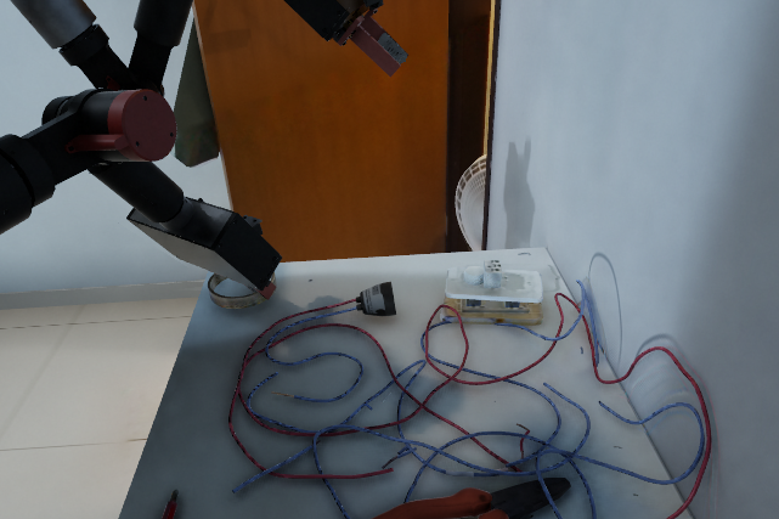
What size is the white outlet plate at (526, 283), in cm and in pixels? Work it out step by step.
Real size ≈ 10.9 cm
Edge pixels: (447, 277), (541, 283)
Size in the image = sqrt((541 - 447)^2 + (283 - 277)^2) = 94 px
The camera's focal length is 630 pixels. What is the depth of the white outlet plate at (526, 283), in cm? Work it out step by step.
Distance = focal length * real size / size in the image = 630 * 10.9 / 94 = 73.1 cm
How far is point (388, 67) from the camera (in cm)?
79.5
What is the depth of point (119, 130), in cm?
46.6
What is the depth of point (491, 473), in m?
0.539
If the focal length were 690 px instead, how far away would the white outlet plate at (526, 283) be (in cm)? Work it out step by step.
Distance = focal length * real size / size in the image = 690 * 10.9 / 94 = 80.0 cm
